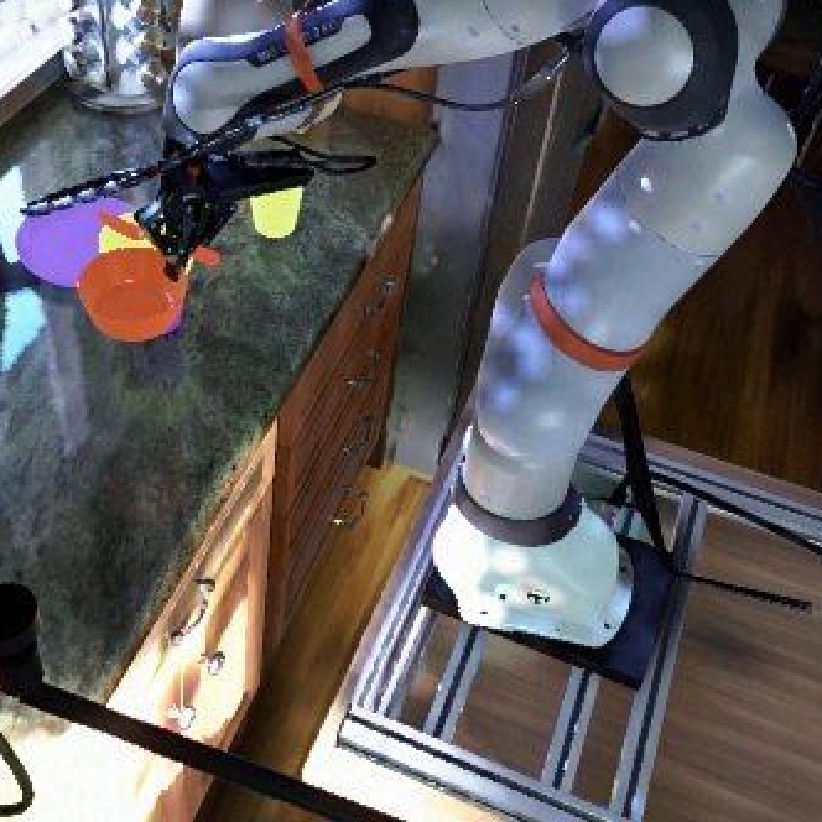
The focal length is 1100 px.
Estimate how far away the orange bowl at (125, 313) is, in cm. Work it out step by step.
True size ~ 11.7 cm
Edges: (79, 294), (185, 294)
Size in the image = 185 - 79 = 106 px
Depth = focal length * true size / size in the image = 1100 * 11.7 / 106 = 121.4 cm
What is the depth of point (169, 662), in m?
1.289
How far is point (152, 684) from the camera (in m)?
1.249
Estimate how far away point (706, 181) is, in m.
0.819
